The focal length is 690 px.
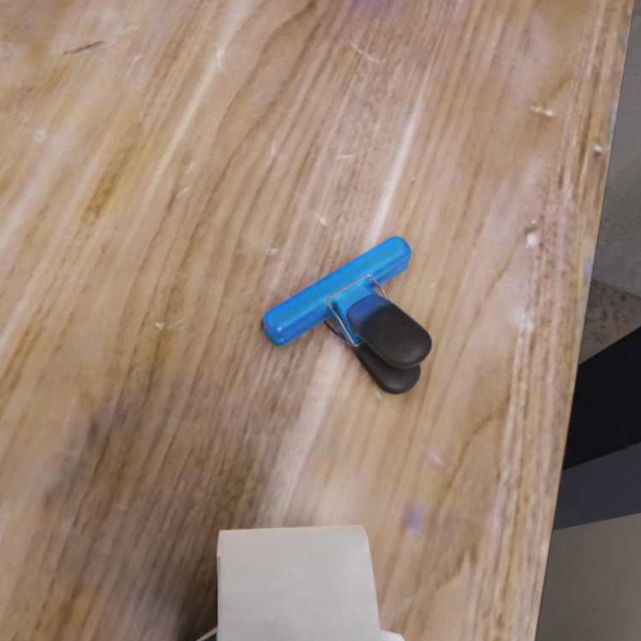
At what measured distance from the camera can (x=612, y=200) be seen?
118.6cm

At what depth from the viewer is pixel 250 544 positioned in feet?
0.508

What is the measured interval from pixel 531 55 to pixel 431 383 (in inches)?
8.42

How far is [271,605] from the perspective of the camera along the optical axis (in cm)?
13.8

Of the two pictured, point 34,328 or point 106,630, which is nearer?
point 106,630

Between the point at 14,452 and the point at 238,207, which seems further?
the point at 238,207

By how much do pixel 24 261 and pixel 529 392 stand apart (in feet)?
0.768

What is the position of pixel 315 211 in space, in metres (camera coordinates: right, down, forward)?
(-0.002, -0.053, 0.333)

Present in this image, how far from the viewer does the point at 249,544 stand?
0.155 m

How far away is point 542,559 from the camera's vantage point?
0.287 meters

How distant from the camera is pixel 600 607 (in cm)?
114.8

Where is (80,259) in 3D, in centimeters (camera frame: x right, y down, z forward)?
(-10.7, -2.7, 30.4)

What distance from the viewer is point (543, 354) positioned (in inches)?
12.76

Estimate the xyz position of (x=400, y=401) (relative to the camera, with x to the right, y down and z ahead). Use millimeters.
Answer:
(36, 36, 304)

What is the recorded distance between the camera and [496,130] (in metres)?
0.371

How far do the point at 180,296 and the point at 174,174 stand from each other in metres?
0.064

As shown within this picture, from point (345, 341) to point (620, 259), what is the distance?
1.170 m

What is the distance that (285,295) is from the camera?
314mm

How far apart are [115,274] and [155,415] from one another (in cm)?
6.7

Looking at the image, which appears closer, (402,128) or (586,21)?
(402,128)

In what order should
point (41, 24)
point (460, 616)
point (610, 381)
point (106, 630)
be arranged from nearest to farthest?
point (106, 630), point (460, 616), point (41, 24), point (610, 381)

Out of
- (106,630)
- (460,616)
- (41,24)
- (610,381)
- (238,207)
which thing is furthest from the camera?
(610,381)

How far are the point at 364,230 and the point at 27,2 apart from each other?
0.210 metres
